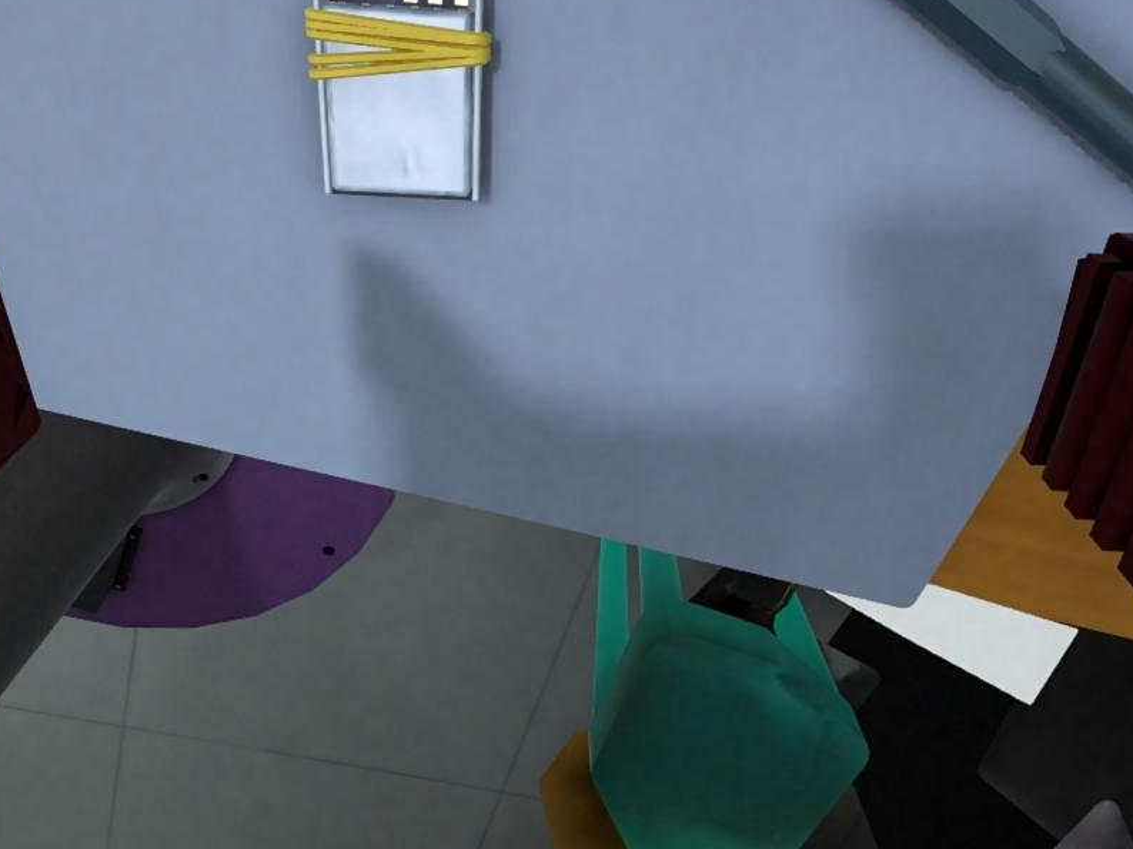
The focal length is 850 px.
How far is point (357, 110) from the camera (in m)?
0.123
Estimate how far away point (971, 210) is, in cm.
13.7
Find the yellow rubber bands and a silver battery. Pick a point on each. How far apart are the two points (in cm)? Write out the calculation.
Yellow rubber bands: at (454, 43), depth ≈ 11.9 cm
Silver battery: at (438, 161), depth ≈ 12.7 cm
Offset in the image plane ≈ 1.5 cm
Depth offset = 12.7 - 11.9 = 0.8 cm
Total distance = √(offset in the image plane² + depth offset²) = √(1.5² + 0.8²) = 1.7 cm
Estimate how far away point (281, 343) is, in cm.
14.5
